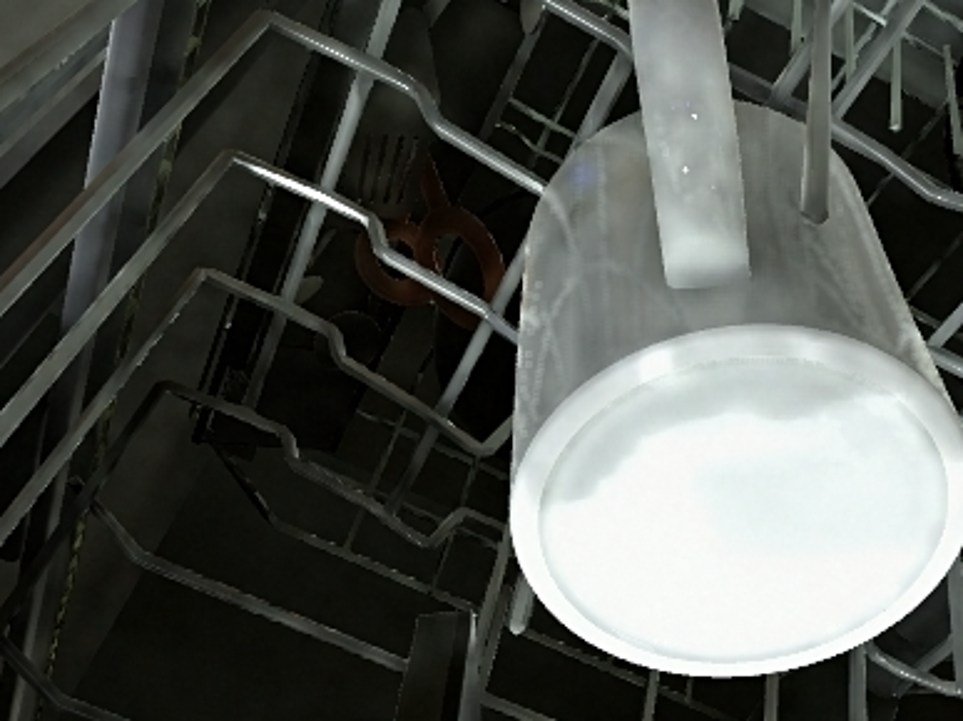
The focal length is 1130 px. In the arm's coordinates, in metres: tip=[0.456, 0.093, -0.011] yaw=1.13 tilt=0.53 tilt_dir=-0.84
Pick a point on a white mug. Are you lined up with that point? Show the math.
White mug: pixel (760, 476)
Going straight down, the gripper lands at: (774, 476)
Offset right in the picture: about -0.002 m
Offset up in the picture: about 0.000 m
Picture right, in the arm's axes = (cos(yaw), sin(yaw)) = (cos(1.13), sin(1.13)) = (0.427, 0.904)
Picture up, in the arm's axes = (-sin(yaw), cos(yaw)) = (-0.904, 0.427)
Move = offset right * picture right + offset up * picture up = -0.002 * (0.427, 0.904) + 0.000 * (-0.904, 0.427) = (-0.001, -0.002) m
New position = tip + move = (0.456, 0.093) + (-0.001, -0.002) = (0.455, 0.091) m
Distance to move = sqrt((-0.001)^2 + (-0.002)^2) = 0.002 m
Lined up (within 0.02 m)? 0.002 < 0.02, so yes
